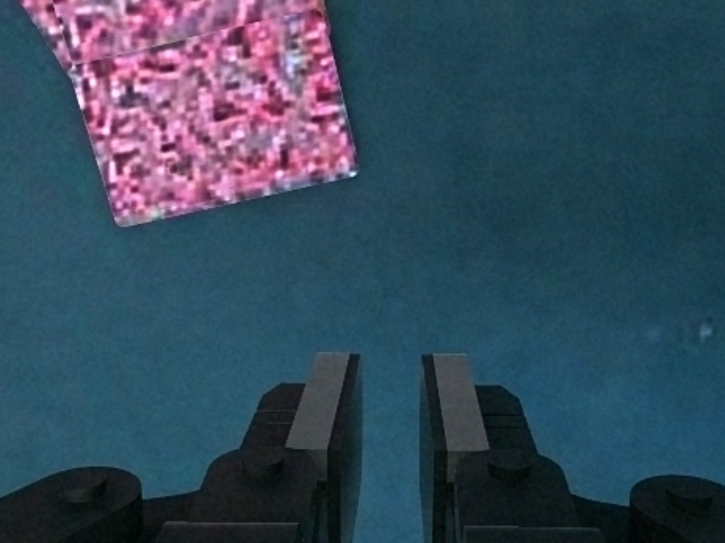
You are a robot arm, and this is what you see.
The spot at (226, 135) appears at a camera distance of 13.7 inches.
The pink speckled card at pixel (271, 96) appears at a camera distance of 13.5 inches.
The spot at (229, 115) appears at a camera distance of 13.6 inches.
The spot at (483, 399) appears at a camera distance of 5.8 inches.
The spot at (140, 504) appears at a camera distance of 4.3 inches.
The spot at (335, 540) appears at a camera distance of 4.9 inches.
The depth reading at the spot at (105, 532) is 4.1 inches.
